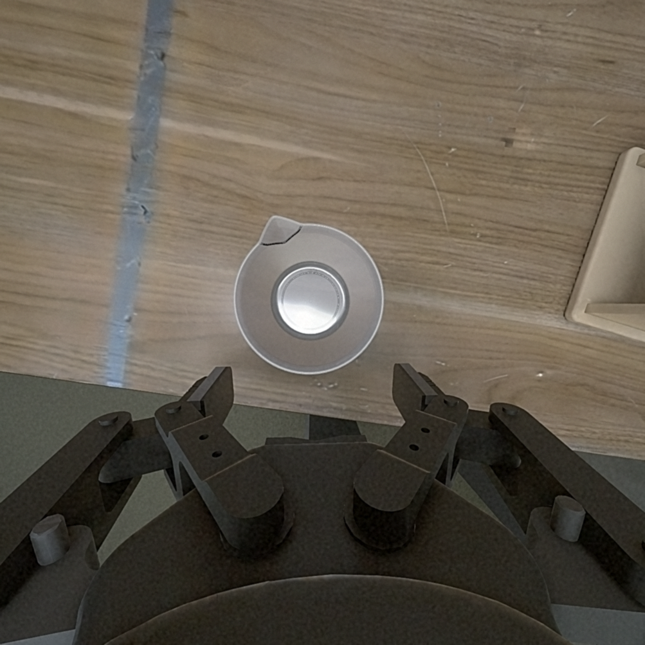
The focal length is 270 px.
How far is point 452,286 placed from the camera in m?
0.236

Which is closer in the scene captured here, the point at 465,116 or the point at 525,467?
the point at 525,467

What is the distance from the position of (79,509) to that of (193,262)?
0.627 feet

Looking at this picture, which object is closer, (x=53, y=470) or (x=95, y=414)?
(x=53, y=470)

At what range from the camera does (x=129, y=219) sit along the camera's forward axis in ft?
0.727

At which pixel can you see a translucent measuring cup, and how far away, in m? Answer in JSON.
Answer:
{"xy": [316, 294], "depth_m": 0.230}

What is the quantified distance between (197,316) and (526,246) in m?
0.288

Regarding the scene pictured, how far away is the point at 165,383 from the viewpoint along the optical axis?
23.2 cm

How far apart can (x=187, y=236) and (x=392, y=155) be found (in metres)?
0.182

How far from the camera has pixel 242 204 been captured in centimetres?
22.4

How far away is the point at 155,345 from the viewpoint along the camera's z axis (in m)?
0.230

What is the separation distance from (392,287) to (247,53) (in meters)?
0.219

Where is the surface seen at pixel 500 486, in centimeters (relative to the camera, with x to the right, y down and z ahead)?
(5.9, 5.4, 9.0)

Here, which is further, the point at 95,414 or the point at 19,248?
the point at 95,414

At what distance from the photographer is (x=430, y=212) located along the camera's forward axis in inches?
9.06

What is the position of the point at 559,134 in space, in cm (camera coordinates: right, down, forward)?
(20.0, -15.8, 22.9)

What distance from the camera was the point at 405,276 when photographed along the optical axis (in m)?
0.233

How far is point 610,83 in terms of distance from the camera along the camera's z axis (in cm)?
22.8
